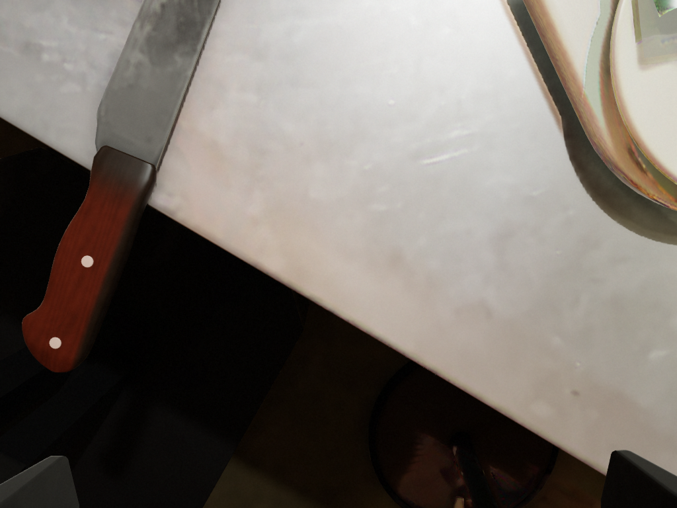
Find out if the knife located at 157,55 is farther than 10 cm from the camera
Yes
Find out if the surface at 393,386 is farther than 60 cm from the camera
Yes
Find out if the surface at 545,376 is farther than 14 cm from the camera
Yes
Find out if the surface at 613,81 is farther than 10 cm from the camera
Yes
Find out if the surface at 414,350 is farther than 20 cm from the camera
Yes
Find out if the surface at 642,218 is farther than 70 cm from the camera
No
